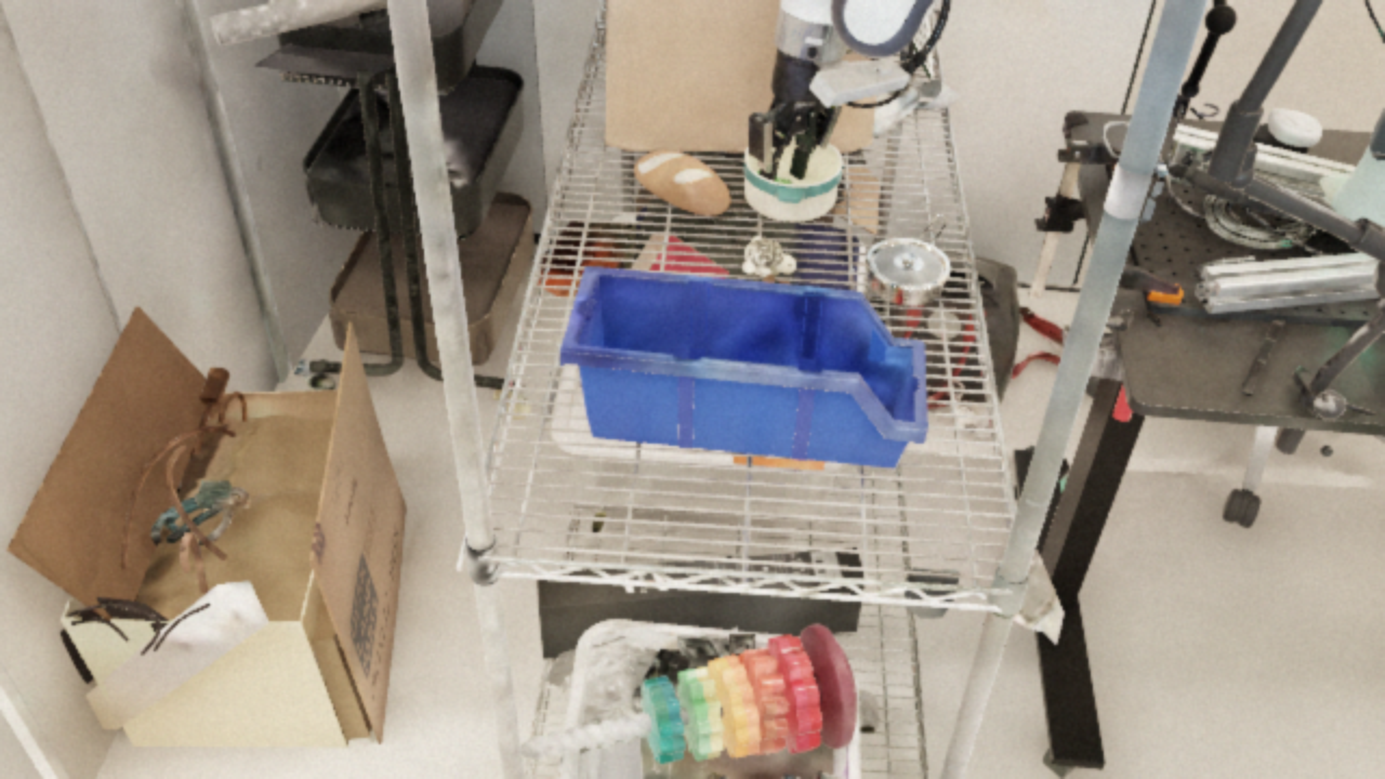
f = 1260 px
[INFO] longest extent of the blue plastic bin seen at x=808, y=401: 0.37 meters
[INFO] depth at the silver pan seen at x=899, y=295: 1.48 meters
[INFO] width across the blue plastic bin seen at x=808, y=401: 0.17 meters
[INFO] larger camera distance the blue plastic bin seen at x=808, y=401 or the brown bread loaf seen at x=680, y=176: The brown bread loaf
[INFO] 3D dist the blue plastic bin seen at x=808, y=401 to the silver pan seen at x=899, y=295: 0.31 meters
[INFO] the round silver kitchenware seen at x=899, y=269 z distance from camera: 1.49 meters
